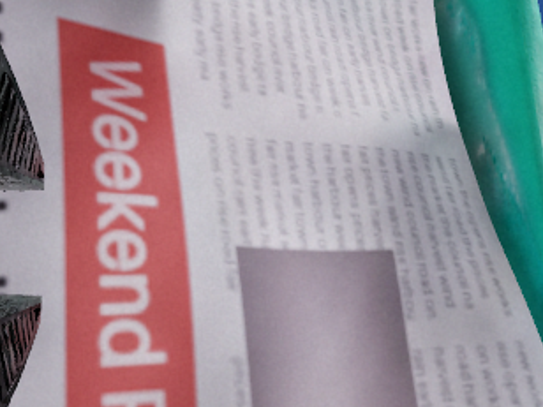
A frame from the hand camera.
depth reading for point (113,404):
24.3cm
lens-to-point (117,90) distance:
27.2cm
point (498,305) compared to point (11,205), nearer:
point (11,205)
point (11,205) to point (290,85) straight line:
10.5cm
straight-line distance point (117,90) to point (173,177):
3.1cm
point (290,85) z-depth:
30.9cm
